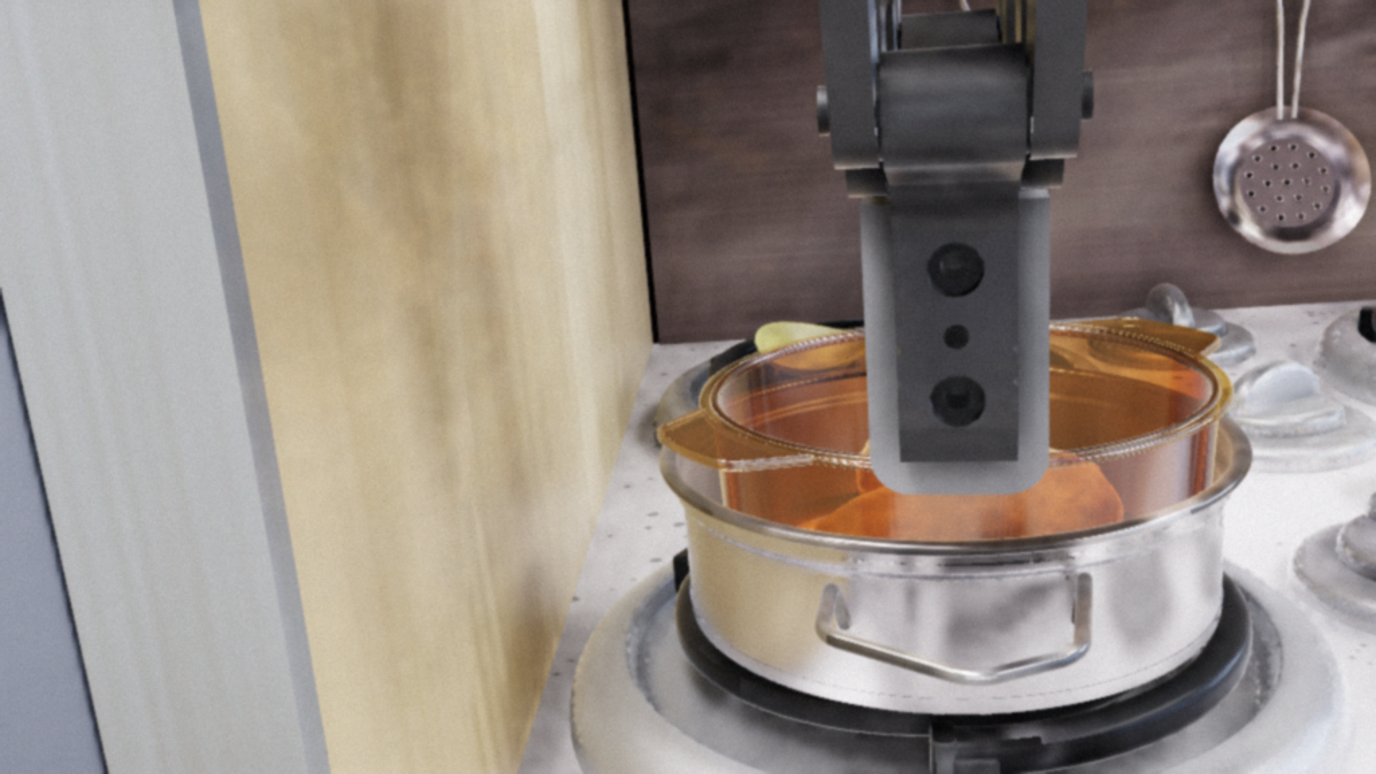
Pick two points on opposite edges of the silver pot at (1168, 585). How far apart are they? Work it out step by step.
True size ≈ 8.2 cm
Opposite edges: (691, 587), (1222, 557)
Apparent size = √((1222 − 691)² + (587 − 557)²) = 532 px
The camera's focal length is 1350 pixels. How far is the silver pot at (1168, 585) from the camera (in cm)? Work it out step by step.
Depth = focal length × true size / apparent size = 1350 × 8.2 / 532 = 20.8 cm
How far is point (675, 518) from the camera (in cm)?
34.0
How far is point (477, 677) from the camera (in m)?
0.207
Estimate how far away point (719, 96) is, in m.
0.487
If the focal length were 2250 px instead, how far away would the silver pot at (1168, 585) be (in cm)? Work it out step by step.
Depth = focal length × true size / apparent size = 2250 × 8.2 / 532 = 34.7 cm
